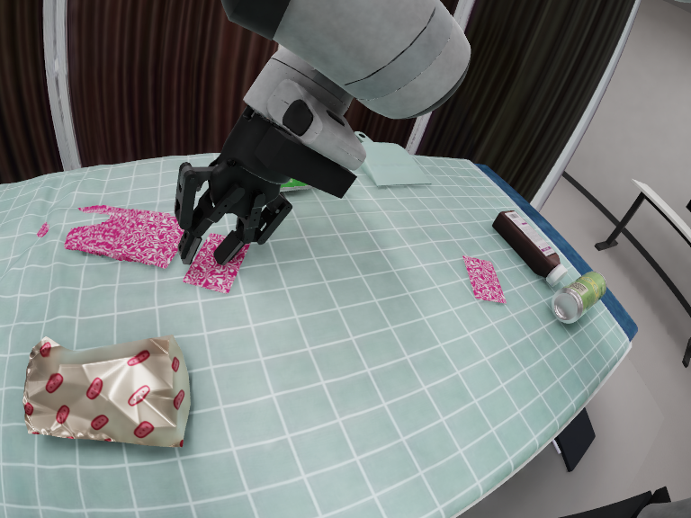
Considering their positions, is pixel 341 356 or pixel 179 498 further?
pixel 341 356

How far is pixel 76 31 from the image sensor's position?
1.118 feet

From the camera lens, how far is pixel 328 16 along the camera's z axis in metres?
0.130

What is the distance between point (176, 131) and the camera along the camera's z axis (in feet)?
1.879

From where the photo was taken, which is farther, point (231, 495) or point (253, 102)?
point (253, 102)

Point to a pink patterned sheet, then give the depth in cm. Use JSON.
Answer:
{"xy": [121, 221], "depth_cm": 34.9}

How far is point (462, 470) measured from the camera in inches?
9.44

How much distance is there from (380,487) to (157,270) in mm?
320

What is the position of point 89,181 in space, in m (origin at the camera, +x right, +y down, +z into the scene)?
(-0.413, -0.126, 0.391)

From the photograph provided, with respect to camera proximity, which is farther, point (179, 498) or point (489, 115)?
point (489, 115)

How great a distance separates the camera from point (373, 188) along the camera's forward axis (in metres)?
0.552

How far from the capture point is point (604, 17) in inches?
21.51

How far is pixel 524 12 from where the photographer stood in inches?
24.71

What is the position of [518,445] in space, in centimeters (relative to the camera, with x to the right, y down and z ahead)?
(18.3, 19.8, 26.4)

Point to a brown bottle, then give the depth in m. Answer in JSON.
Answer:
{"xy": [547, 261], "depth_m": 0.459}

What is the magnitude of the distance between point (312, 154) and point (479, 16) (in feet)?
2.822

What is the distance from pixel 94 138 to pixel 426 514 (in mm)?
839

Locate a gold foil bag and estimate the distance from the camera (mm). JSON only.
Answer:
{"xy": [104, 385], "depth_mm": 177}

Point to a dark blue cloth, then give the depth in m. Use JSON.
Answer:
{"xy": [537, 217], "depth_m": 0.661}

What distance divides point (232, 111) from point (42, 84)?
46.6cm

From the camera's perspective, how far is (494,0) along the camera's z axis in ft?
2.065

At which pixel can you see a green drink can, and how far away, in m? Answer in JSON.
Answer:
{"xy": [569, 308], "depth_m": 0.402}
